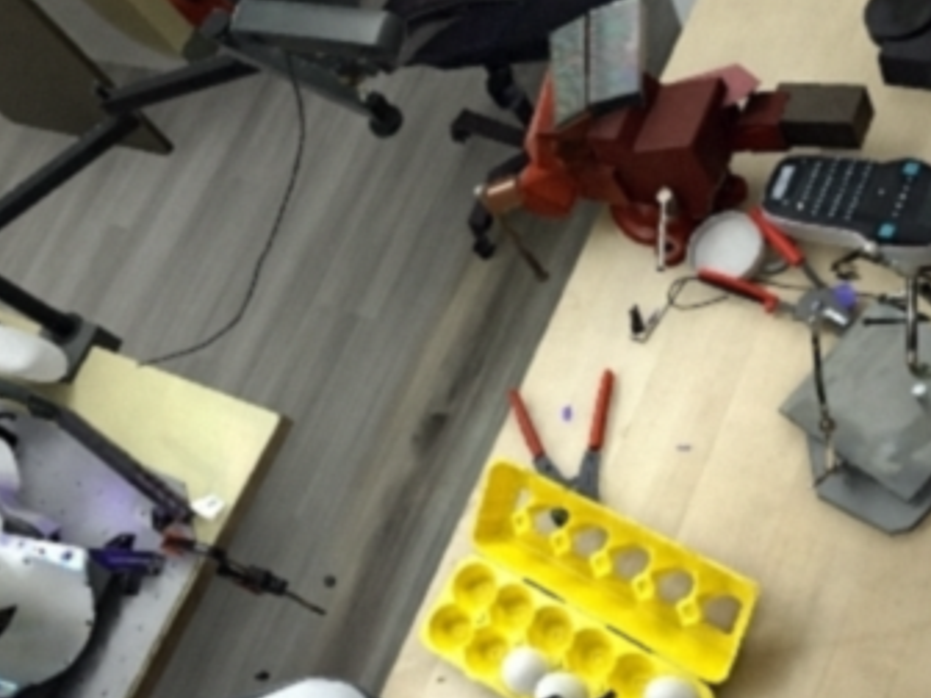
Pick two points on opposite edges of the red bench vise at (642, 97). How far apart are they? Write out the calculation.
True span ≈ 24.2 cm
Endpoints: (590, 16), (717, 214)
Apparent span = √((717 − 590)² + (214 − 16)²) = 235 px
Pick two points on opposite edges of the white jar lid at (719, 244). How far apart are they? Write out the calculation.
True span ≈ 8.2 cm
Endpoints: (689, 241), (764, 250)
Apparent span = √((764 − 689)² + (250 − 241)²) = 76 px
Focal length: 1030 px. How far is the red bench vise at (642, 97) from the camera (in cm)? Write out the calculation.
Depth = focal length × true span / apparent span = 1030 × 24.2 / 235 = 106.1 cm
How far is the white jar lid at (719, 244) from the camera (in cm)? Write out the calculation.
Depth = focal length × true span / apparent span = 1030 × 8.2 / 76 = 111.1 cm
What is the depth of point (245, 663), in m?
2.213
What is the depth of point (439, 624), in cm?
102.9
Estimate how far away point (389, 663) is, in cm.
209.7
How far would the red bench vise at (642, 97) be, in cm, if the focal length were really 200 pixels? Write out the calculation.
Depth = focal length × true span / apparent span = 200 × 24.2 / 235 = 20.6 cm
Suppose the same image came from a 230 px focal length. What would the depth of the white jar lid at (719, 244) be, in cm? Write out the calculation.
Depth = focal length × true span / apparent span = 230 × 8.2 / 76 = 24.8 cm
